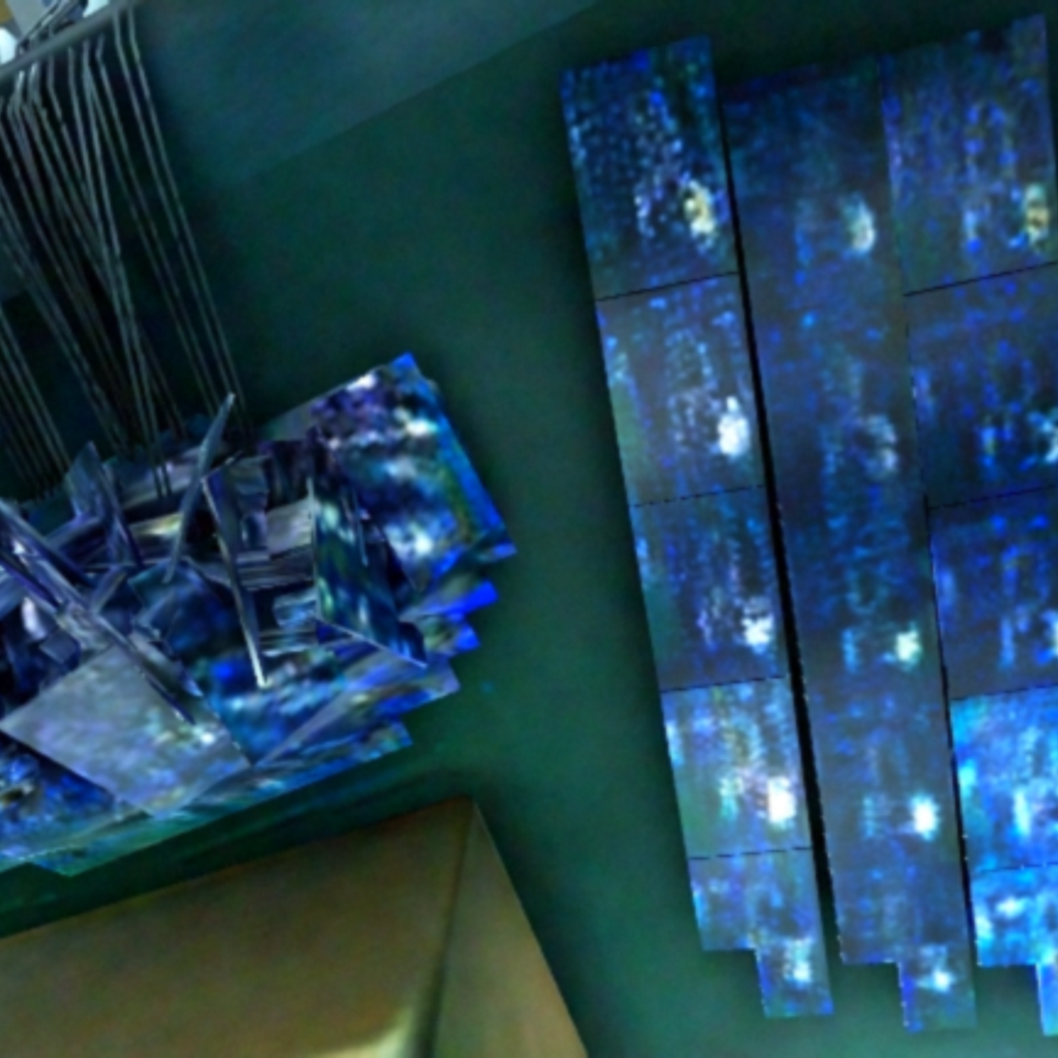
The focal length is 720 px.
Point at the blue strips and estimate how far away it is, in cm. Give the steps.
Position in the image: (851, 476)
Edges: (799, 68), (890, 962)
Apparent span = sqrt((890 - 799)^2 + (962 - 68)^2) = 899 px
Actual span ≈ 18.4 cm
Distance from the camera = focal length * actual span / apparent span = 720 * 18.4 / 899 = 14.7 cm
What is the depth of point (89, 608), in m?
0.12
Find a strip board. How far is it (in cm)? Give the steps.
Position in the image: (682, 415)
Edges: (666, 286), (700, 494)
Apparent span = sqrt((700 - 666)^2 + (494 - 286)^2) = 211 px
Actual span ≈ 4.0 cm
Distance from the camera = focal length * actual span / apparent span = 720 * 4.0 / 211 = 13.6 cm
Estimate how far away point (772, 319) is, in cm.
13.6
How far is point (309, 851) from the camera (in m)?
0.18
